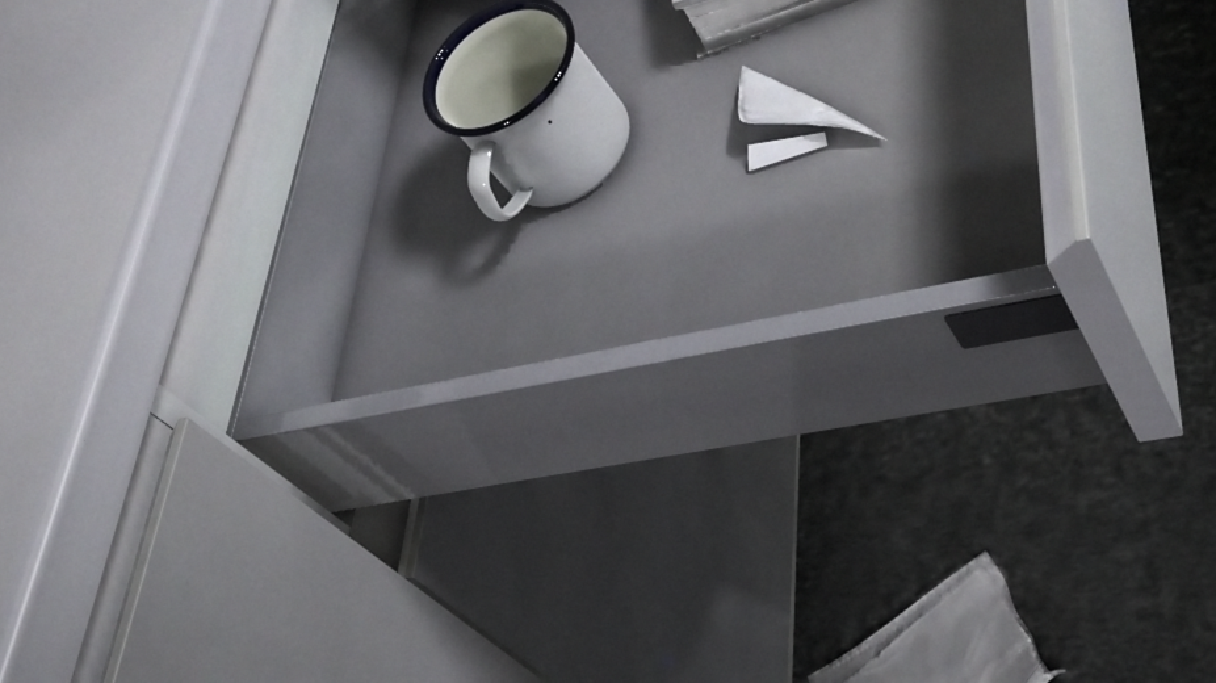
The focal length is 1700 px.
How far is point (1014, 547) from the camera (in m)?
1.474
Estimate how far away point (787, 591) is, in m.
1.374
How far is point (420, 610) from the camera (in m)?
0.893
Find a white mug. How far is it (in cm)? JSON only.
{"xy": [533, 89], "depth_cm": 97.1}
